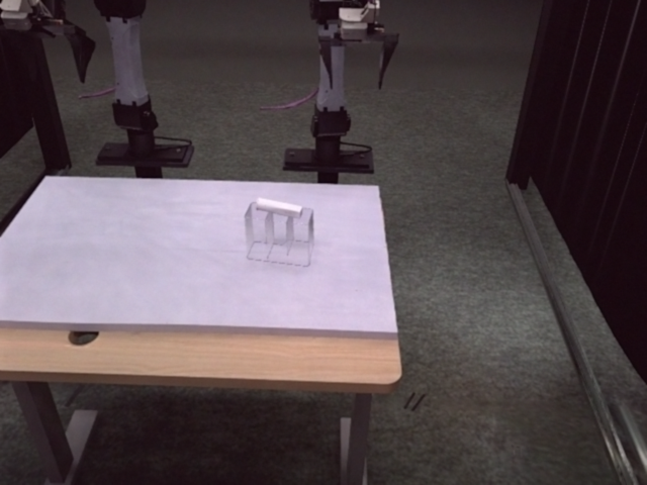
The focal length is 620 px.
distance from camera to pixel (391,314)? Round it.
Approximately 1.1 m.

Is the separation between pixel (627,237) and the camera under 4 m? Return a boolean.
True

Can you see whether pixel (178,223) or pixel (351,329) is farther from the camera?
Pixel (178,223).

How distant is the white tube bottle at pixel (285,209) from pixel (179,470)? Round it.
Approximately 0.8 m.

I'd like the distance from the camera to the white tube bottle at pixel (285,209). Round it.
Approximately 1.2 m.

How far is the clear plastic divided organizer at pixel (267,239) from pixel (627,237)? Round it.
Approximately 1.2 m.

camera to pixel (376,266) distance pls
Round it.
Approximately 1.2 m.

